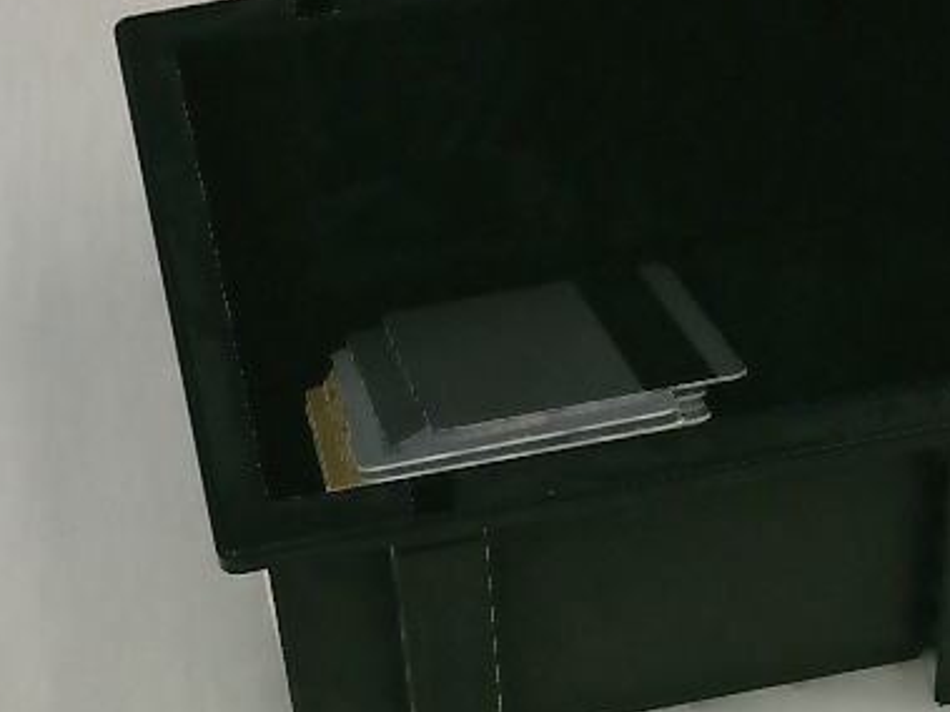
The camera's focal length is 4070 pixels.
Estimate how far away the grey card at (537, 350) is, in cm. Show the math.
Real span ≈ 5.4 cm
Edges: (406, 375), (709, 318)
Span in pixels = √((709 - 406)² + (375 - 318)²) = 308 px
Distance = focal length · real span / span in pixels = 4070 · 5.4 / 308 = 71.4 cm
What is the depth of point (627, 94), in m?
0.729
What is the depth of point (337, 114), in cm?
71.8
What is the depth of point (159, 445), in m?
0.745
